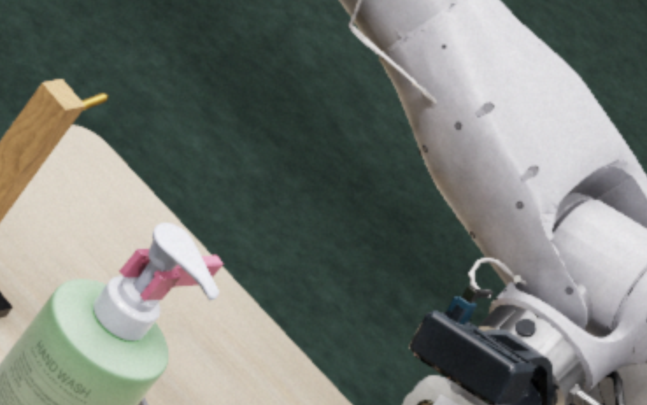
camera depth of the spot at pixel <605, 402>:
2.69 meters
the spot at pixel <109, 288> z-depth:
2.25 meters
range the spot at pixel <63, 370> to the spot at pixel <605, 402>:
0.55 meters
